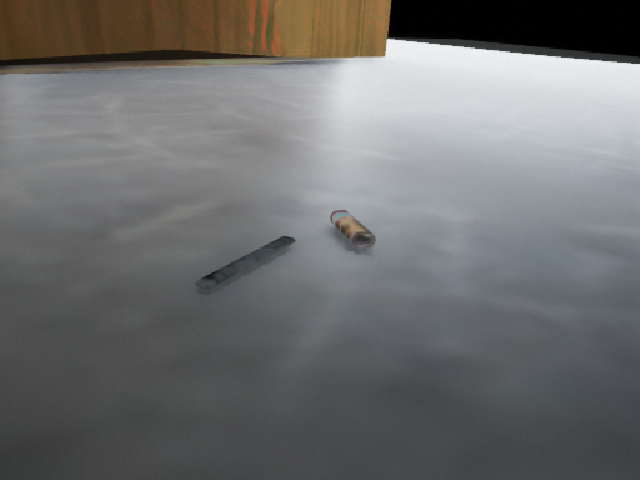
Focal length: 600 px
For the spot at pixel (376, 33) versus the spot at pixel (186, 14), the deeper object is the spot at pixel (376, 33).
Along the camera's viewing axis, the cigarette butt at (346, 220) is 0.358 metres out.
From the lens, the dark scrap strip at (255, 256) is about 0.315 metres away.
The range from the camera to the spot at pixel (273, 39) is 1.337 metres.
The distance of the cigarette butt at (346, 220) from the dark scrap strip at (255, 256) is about 0.069 metres.
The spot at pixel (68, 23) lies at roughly 0.989 metres from the camera.
